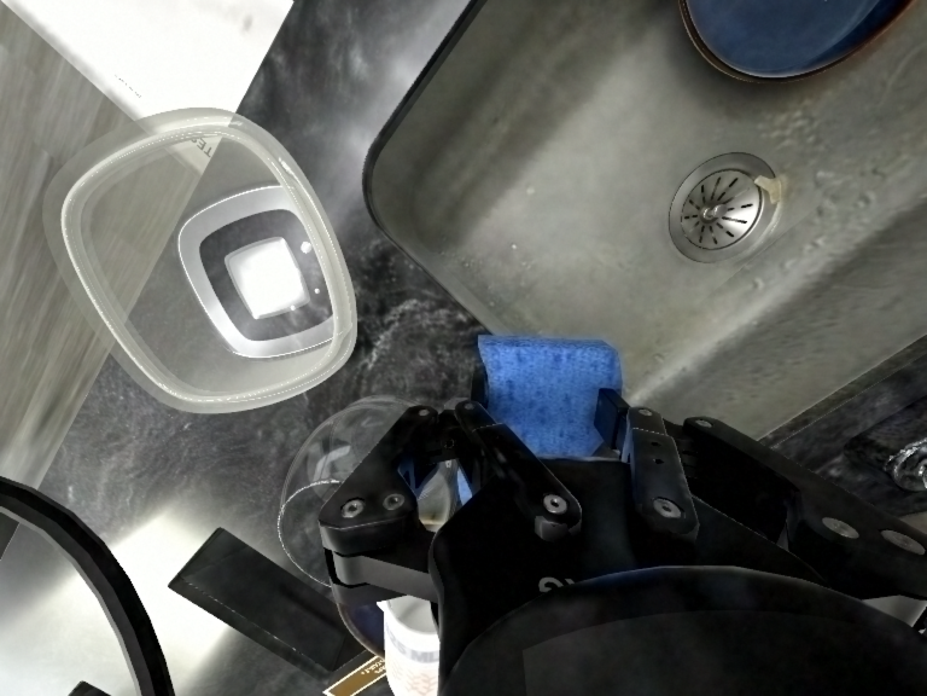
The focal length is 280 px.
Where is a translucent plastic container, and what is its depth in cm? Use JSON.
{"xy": [155, 232], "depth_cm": 21.1}
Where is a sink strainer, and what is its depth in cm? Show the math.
Pixel: (717, 209)
Opposite edges: (696, 186), (744, 234)
Size in the image = √((744 − 696)² + (234 − 186)²) = 68 px
Actual size ≈ 8.3 cm
Depth = focal length × actual size / size in the image = 280 × 8.3 / 68 = 34.2 cm
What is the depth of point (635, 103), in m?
0.297
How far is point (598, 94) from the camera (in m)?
0.297
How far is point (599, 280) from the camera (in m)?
0.349
